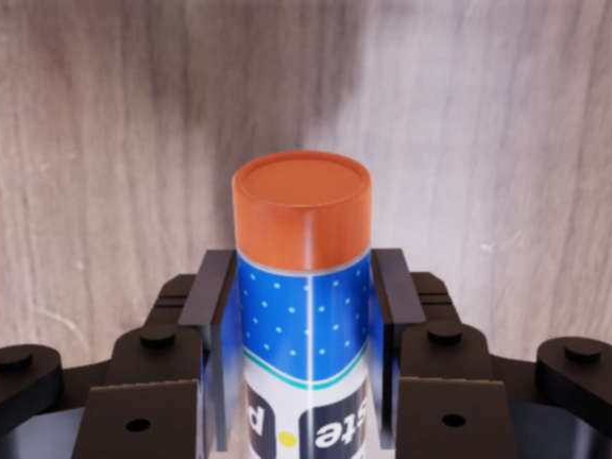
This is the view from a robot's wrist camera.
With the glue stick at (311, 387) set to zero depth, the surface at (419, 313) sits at -0.8 in.
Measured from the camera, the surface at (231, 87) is 8.1 in away.
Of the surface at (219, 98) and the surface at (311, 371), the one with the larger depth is the surface at (219, 98).
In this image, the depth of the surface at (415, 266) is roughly 9.0 in.
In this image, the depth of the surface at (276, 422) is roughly 6.0 in.
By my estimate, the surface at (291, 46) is 7.9 in from the camera.
